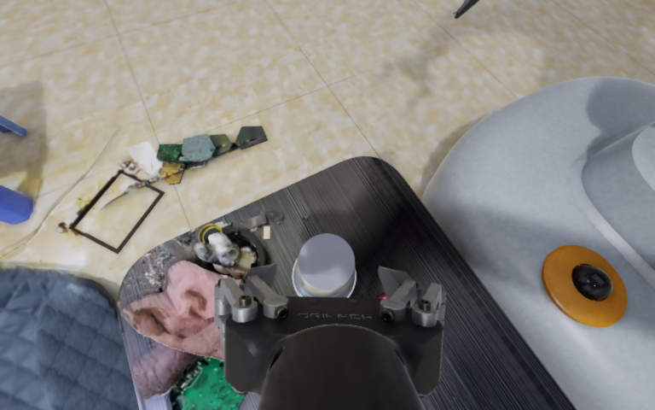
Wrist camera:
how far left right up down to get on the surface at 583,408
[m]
Adjust 0.325 metres right and 0.211 metres down.
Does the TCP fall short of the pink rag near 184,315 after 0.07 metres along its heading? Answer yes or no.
no
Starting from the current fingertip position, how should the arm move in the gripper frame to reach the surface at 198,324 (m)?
Looks like 0.132 metres left, 0.073 metres down and 0.042 metres forward.
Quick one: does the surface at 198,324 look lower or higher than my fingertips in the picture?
The surface at 198,324 is lower in the picture.
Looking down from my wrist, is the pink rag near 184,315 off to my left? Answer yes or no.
yes
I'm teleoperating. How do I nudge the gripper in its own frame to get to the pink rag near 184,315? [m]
The TCP reaches the pink rag near 184,315 after a tool-frame translation of 0.144 metres left, 0.062 metres down and 0.039 metres forward.
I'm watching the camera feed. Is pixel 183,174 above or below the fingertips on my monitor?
In the picture, pixel 183,174 is above the fingertips.
